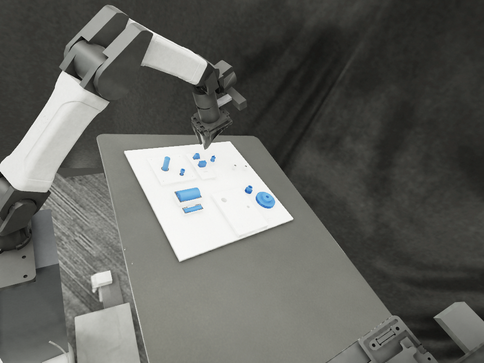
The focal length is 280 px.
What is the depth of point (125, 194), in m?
0.711
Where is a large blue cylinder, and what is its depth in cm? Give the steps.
Pixel: (188, 193)
Edge pixels: (177, 196), (200, 192)
Apparent size = sqrt((200 - 177)^2 + (196 - 192)^2) = 23 px
Physical size ≈ 6.1 cm
Depth = focal length * physical size / apparent size = 280 * 6.1 / 23 = 74.3 cm
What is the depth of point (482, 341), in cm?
22.8
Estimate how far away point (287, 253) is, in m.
0.760
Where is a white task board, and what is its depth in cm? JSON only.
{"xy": [231, 222], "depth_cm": 73.9}
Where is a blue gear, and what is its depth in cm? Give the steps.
Pixel: (267, 200)
Edge pixels: (256, 195), (274, 205)
Apparent size = sqrt((274 - 256)^2 + (205 - 195)^2) = 21 px
Physical size ≈ 6.1 cm
Depth = focal length * physical size / apparent size = 280 * 6.1 / 21 = 81.3 cm
